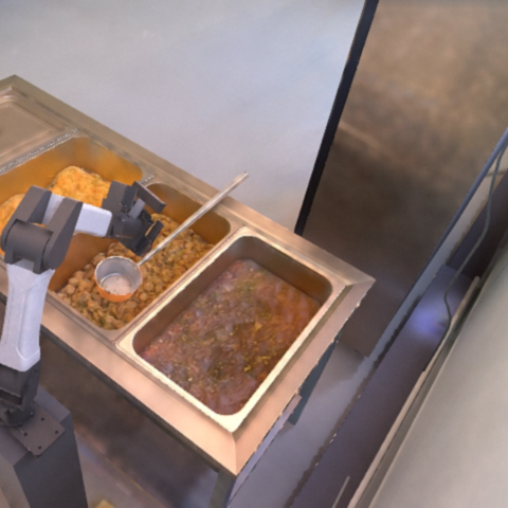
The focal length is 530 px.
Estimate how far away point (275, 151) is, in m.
3.113
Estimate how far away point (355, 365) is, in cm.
214.7
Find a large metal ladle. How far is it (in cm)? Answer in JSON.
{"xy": [120, 278], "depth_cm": 148.6}
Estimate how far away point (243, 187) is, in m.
2.848
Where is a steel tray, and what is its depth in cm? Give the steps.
Location: (215, 267)
Edges: (184, 280), (288, 359)
Apparent size = sqrt((288 - 184)**2 + (359 - 280)**2) = 131 px
Physical size ~ 32.6 cm
Depth = focal length * physical size / apparent size = 530 * 32.6 / 131 = 131.9 cm
